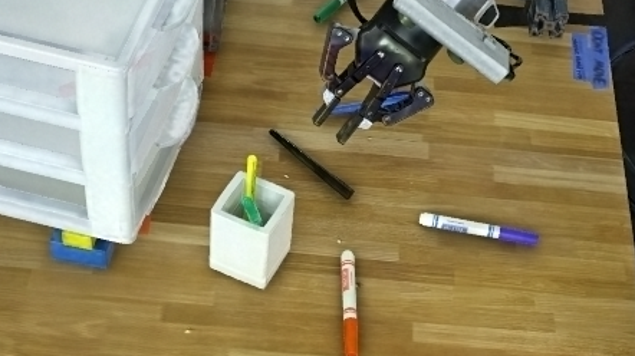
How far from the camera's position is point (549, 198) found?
153.8 cm

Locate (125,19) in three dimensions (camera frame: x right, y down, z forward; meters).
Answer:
(-0.181, -0.150, 1.244)

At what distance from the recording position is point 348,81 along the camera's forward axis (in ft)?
4.409

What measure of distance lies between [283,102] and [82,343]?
0.419 meters

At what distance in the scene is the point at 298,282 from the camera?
142.9 centimetres

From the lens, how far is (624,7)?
2963 millimetres

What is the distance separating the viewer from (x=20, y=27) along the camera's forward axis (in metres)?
1.225

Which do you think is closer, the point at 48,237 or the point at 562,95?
the point at 48,237

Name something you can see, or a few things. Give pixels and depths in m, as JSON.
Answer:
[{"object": "white pen holder", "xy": [257, 246], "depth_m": 1.366}, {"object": "small blue box", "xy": [84, 253], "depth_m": 1.406}]

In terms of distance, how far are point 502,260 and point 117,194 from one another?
0.445 metres

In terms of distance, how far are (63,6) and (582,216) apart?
0.651 metres

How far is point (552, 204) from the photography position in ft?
5.028

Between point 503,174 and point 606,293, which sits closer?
point 606,293

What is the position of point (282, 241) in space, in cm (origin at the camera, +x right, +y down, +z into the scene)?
(-3.8, 6.9, 141.0)

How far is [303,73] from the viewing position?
164.7 centimetres

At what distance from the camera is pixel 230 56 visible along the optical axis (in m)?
1.657

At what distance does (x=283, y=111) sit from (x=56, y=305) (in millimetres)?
385

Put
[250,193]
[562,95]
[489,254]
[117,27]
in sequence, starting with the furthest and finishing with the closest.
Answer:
1. [562,95]
2. [489,254]
3. [250,193]
4. [117,27]
